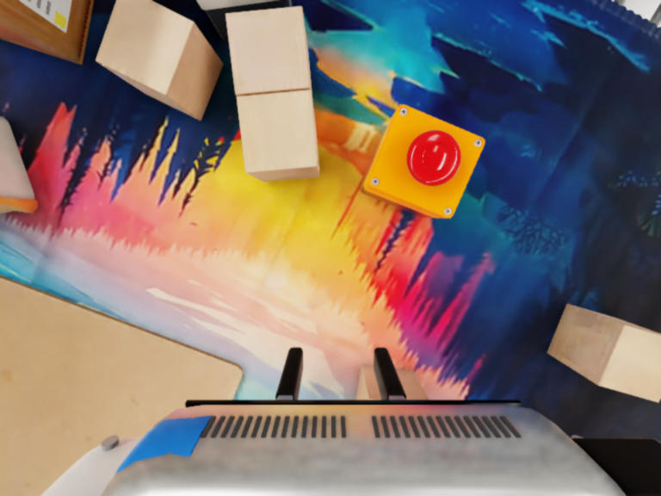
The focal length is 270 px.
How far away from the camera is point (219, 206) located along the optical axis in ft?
0.918

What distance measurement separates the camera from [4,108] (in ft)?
0.881

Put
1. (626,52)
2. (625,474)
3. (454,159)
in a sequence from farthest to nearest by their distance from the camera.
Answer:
(626,52) > (454,159) > (625,474)

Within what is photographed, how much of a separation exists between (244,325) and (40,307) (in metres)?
0.214

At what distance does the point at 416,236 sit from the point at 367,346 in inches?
5.13

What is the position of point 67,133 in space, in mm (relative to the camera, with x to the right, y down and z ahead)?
(-262, -114, 271)

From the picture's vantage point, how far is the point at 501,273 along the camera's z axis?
0.946ft

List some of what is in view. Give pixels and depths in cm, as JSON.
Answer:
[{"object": "wooden block", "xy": [269, 158], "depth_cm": 21.7}, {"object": "orange button box", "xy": [416, 182], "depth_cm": 21.7}]

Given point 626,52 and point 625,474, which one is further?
point 626,52

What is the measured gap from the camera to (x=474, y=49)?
0.861 ft

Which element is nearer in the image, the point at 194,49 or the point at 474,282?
the point at 194,49

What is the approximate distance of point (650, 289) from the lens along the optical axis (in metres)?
0.290

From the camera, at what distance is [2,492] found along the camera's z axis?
1.025 feet

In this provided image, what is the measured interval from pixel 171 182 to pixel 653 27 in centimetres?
49.2

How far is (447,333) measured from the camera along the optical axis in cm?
29.6

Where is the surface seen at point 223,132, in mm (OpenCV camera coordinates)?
(-107, -115, 271)

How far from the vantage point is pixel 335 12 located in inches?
10.18

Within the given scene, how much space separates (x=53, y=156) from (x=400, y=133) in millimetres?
338
